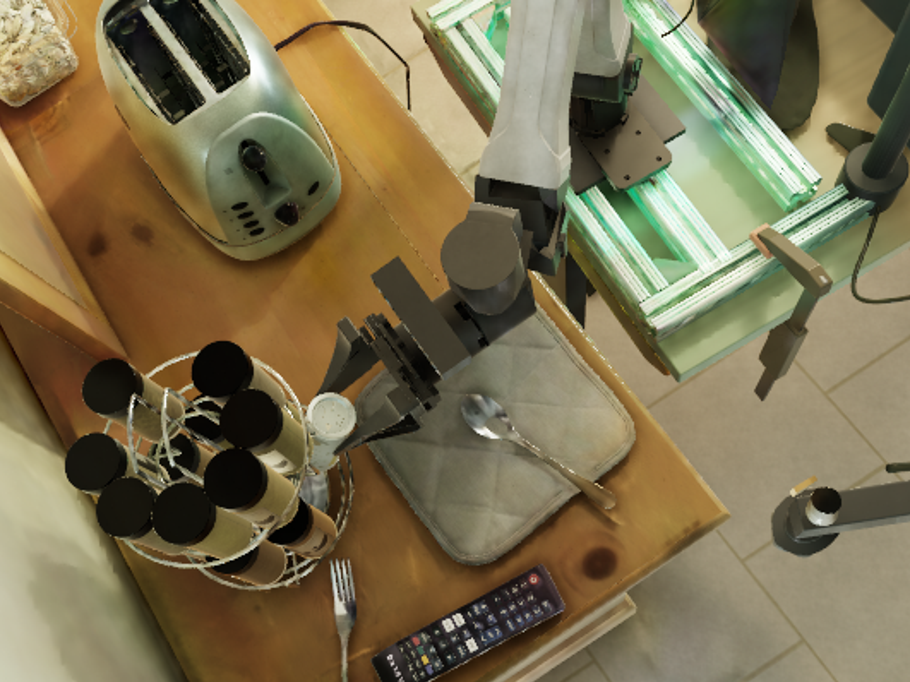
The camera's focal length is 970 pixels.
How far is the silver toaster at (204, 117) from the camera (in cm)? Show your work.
True span ≈ 16.2 cm
Endpoints: (142, 156), (285, 68)
Apparent span = √((285 − 142)² + (156 − 68)²) = 168 px
Depth = focal length × true span ÷ apparent span = 970 × 16.2 ÷ 168 = 93.5 cm
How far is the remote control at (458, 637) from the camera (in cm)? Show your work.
True span ≈ 17.2 cm
Endpoints: (380, 680), (555, 584)
Apparent span = √((555 − 380)² + (680 − 584)²) = 200 px
Depth = focal length × true span ÷ apparent span = 970 × 17.2 ÷ 200 = 83.4 cm
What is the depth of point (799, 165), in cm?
103.6
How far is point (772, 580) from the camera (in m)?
1.660
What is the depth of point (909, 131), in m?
0.926
